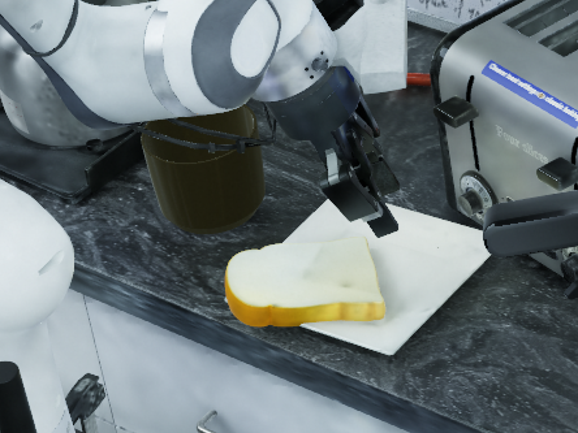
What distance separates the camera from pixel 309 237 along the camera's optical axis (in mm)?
2786

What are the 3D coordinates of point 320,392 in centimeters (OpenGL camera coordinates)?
(2.8, -15.3, -268.3)

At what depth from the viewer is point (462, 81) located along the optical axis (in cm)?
267.8

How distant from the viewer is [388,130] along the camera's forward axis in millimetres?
2930

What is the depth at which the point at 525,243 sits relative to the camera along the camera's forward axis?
2.111m

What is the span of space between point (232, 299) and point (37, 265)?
0.401 meters

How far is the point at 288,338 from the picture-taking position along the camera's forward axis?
8.839 feet

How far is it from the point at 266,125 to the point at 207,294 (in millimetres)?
264

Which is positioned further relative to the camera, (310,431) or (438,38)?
(438,38)

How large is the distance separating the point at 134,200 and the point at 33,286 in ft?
1.939

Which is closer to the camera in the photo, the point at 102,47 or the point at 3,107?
the point at 102,47

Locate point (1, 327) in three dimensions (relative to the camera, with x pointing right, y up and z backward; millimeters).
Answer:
(-218, -84, -2331)

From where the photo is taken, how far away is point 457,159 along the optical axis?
274.2 centimetres

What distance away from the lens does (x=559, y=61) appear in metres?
2.641

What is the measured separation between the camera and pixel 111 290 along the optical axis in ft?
9.256

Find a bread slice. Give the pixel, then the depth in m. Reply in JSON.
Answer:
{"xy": [280, 275], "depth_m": 2.710}

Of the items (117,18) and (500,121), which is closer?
(117,18)

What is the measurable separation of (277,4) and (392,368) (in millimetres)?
346
